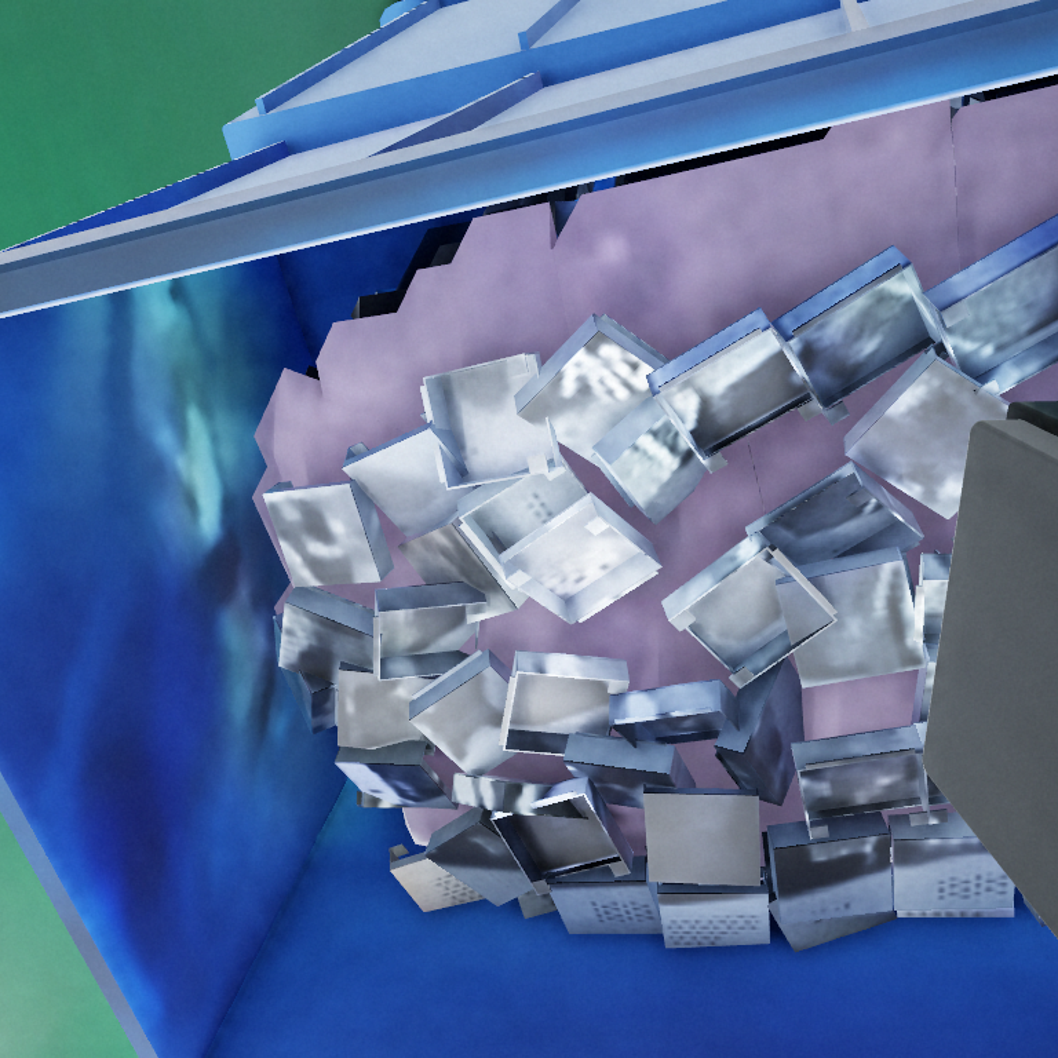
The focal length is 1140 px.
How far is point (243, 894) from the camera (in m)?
0.535
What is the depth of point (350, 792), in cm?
62.4
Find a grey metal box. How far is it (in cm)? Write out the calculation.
Location: (324, 517)
Edge pixels: (314, 484), (345, 584)
Size in the image = sqrt((345 - 314)^2 + (584 - 484)^2) = 105 px
Actual size: about 4.3 cm
Distance = focal length * actual size / size in the image = 1140 * 4.3 / 105 = 46.7 cm
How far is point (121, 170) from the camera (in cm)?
103.8
